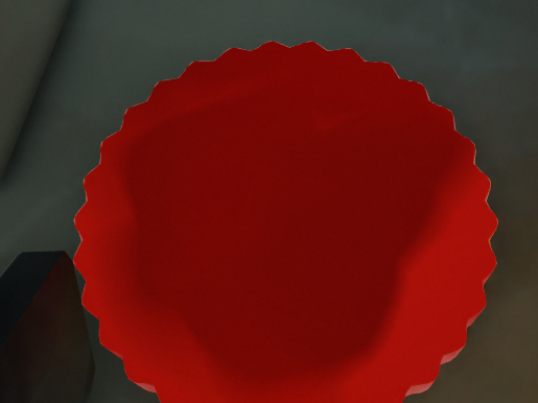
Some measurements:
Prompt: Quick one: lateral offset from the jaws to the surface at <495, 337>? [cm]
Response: Right by 3.2 cm.

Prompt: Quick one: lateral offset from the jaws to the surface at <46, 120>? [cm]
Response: Left by 5.9 cm.

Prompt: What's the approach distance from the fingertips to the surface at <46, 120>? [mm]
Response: 61 mm.

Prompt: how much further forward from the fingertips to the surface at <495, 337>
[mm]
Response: 25 mm.

